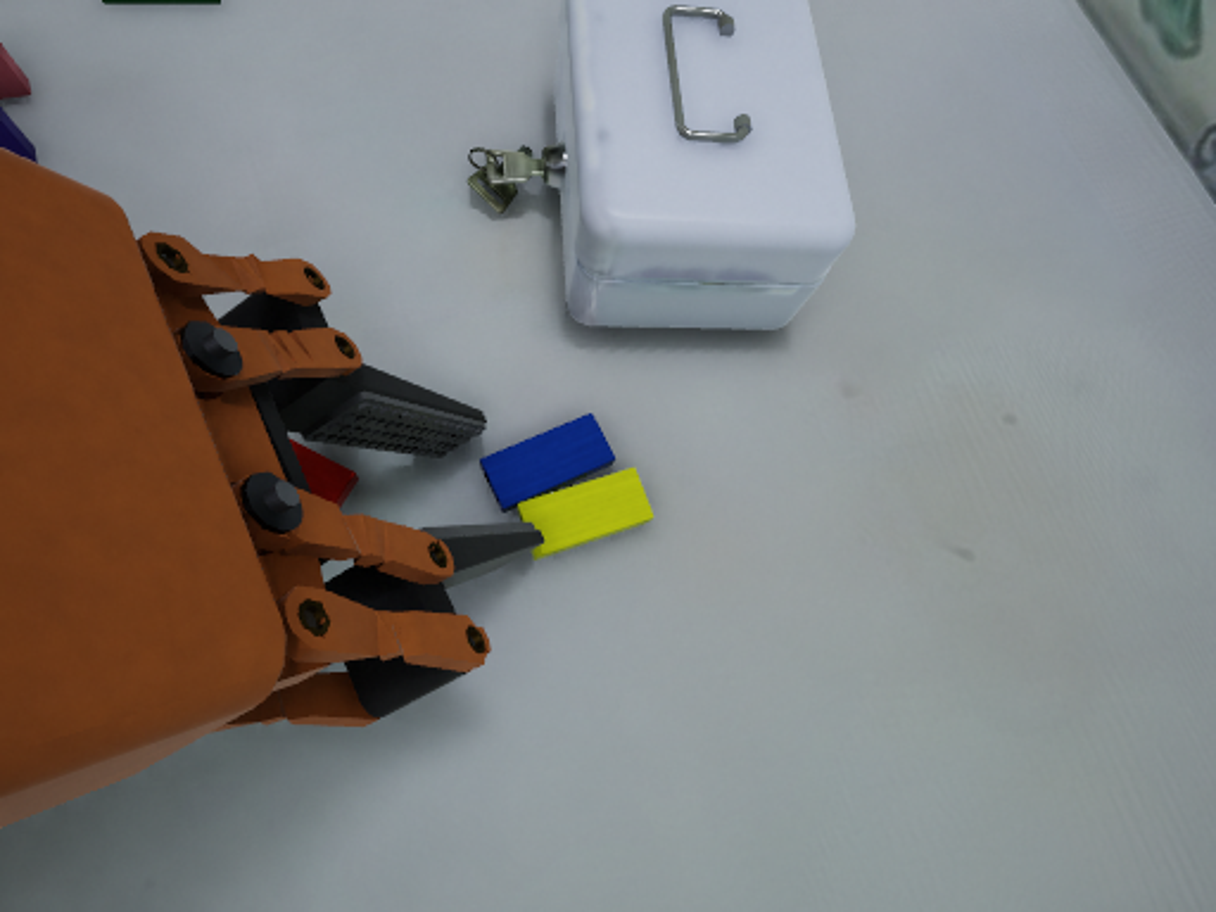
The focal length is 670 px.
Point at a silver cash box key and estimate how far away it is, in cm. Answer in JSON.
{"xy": [509, 172], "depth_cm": 24.7}
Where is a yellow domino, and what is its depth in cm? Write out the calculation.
Location: (556, 523)
Endpoints: (576, 484), (594, 541)
Size in pixels = √((594 − 576)² + (541 − 484)²) = 60 px
Physical size ≈ 2.0 cm
Depth = focal length × physical size ÷ size in pixels = 670 × 2.0 ÷ 60 = 22.3 cm
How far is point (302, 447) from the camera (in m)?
0.213
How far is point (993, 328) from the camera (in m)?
0.285
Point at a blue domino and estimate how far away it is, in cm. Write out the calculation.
Location: (528, 476)
Endpoints: (491, 486), (602, 437)
Size in pixels = √((602 − 491)² + (486 − 437)²) = 121 px
Physical size ≈ 4.2 cm
Depth = focal length × physical size ÷ size in pixels = 670 × 4.2 ÷ 121 = 23.3 cm
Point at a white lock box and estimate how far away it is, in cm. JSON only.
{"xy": [751, 181], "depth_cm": 20.8}
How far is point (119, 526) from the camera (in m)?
0.075
